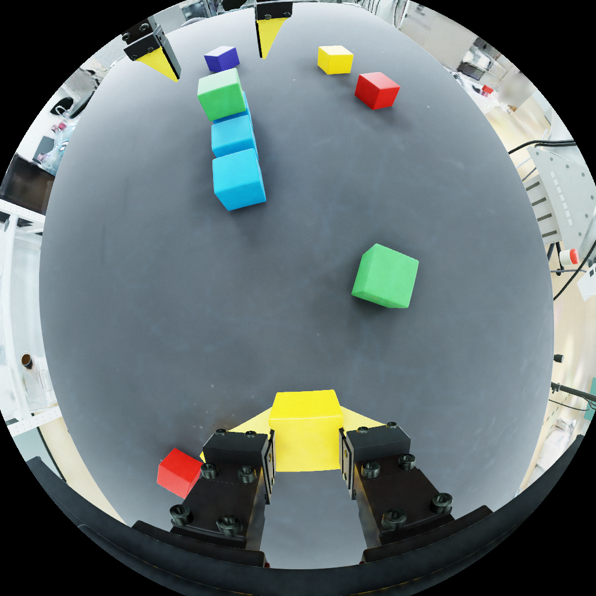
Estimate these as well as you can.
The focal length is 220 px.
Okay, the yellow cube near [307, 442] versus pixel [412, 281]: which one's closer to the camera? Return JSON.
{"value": "yellow cube near [307, 442]"}
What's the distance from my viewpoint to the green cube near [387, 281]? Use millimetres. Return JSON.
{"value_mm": 116}
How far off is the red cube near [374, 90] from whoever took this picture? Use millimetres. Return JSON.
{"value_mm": 129}
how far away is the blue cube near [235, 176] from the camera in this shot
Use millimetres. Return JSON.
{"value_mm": 120}
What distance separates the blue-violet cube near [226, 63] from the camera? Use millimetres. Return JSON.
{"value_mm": 146}
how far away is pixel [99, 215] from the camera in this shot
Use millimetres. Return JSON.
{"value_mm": 154}
